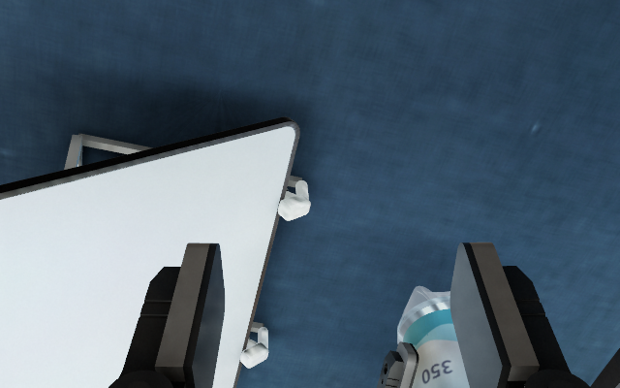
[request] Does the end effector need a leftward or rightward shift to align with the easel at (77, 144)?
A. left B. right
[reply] A
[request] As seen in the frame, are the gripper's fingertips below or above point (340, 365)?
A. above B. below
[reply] A
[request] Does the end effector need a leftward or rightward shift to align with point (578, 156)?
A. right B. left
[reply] A
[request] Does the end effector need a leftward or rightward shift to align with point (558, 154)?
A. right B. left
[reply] A
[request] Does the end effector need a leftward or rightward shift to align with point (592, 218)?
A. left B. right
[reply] B
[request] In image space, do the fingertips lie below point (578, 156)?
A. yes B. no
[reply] A
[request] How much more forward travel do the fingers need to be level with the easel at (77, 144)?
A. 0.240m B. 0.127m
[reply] A
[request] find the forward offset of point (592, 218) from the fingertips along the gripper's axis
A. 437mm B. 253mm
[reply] B
